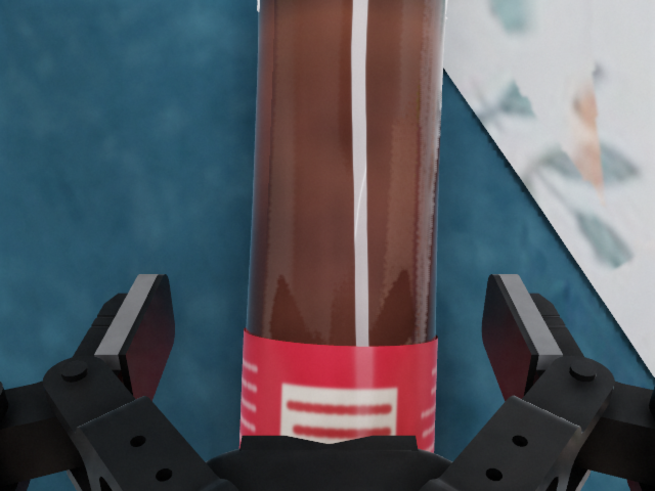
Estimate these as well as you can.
how much further does the gripper need to advance to be level with the surface at <348, 125>
(Unit: inches) Answer in JSON.
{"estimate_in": 0.5}

how much further does the gripper need to advance to be level with the surface at <96, 70>
(Unit: inches) Answer in JSON.
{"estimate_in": 3.1}

how much further does the gripper need to advance to be level with the surface at <608, 36>
(Unit: inches) Answer in JSON.
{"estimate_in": 3.2}

